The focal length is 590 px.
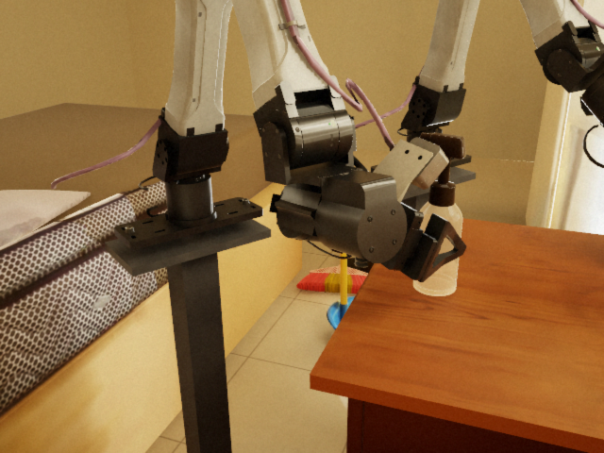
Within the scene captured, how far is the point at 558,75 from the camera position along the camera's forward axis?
30.71 inches

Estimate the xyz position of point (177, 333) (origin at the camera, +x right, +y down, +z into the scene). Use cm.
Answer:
(-18.8, 16.2, 89.0)

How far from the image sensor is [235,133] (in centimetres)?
179.7

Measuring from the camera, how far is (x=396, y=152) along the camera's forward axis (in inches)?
24.16

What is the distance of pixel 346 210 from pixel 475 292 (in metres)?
0.26

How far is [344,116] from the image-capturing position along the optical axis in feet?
1.77

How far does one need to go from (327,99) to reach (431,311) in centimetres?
25.8

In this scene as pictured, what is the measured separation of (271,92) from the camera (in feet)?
1.71

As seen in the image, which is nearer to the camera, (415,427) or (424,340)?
(415,427)

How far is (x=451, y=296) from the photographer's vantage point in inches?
26.26

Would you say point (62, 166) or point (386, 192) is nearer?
point (386, 192)

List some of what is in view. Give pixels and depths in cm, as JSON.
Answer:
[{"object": "broom", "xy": [324, 277], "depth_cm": 209.4}]

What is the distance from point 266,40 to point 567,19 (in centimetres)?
46.4

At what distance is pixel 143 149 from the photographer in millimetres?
1633

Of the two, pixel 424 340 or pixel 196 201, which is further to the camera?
pixel 196 201

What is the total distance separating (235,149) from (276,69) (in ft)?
4.04

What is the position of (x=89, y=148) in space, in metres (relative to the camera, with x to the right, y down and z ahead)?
(-0.597, -0.218, 1.649)

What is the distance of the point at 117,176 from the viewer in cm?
140.7
